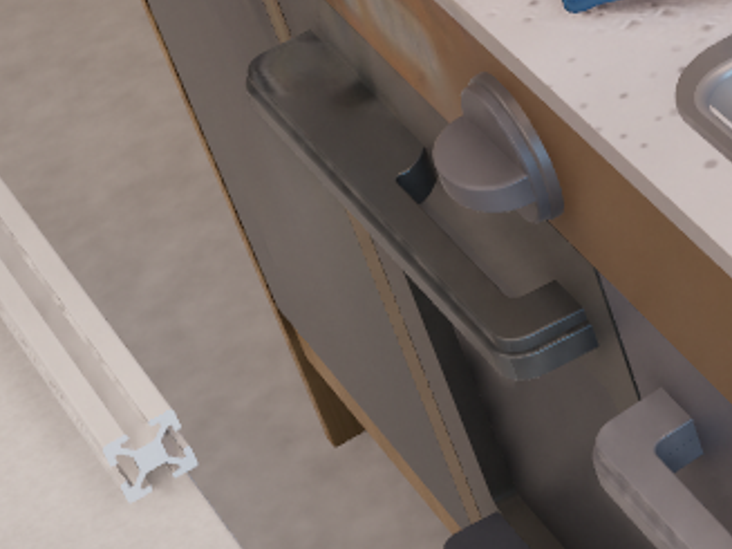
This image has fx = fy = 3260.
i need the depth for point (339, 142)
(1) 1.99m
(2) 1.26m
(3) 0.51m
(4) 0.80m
2
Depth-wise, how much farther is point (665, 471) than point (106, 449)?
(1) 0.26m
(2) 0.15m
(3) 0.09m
1
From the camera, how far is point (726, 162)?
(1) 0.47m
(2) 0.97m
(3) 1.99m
2
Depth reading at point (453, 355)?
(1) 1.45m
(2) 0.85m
1
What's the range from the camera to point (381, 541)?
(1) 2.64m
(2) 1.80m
2
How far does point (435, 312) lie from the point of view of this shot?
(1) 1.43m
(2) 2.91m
1
